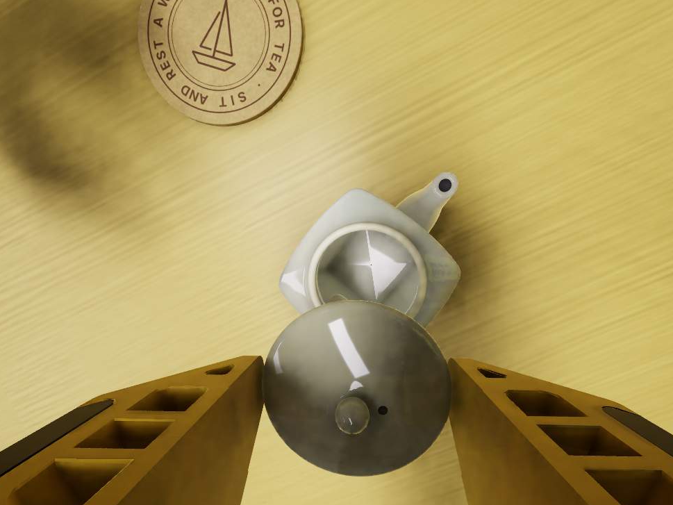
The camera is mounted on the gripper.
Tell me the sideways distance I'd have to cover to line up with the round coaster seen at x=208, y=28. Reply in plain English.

Close to 0.085 m to the left.

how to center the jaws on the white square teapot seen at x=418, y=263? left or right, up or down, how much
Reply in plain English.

0.024 m to the right and 0.015 m up in the tool frame.

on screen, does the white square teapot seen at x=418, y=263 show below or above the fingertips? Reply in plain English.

The white square teapot seen at x=418, y=263 appears above the fingertips in the 2D image.

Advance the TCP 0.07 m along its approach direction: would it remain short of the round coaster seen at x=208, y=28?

yes

